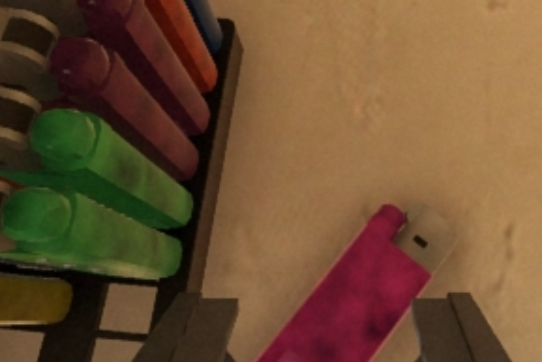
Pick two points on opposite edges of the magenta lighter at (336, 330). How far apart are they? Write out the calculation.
Physical span ≈ 2.3 cm
Edge pixels: (300, 304), (374, 358)
Span in pixels = √((374 − 300)² + (358 − 304)²) = 92 px
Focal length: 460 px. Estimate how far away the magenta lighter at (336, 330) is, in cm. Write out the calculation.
Distance from the camera = focal length × physical span / span in pixels = 460 × 2.3 / 92 = 11.5 cm
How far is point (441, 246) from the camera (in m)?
0.13
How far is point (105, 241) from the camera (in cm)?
8.3
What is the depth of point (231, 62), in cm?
14.6
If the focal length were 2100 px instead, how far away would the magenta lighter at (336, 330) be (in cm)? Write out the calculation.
Distance from the camera = focal length × physical span / span in pixels = 2100 × 2.3 / 92 = 52.5 cm
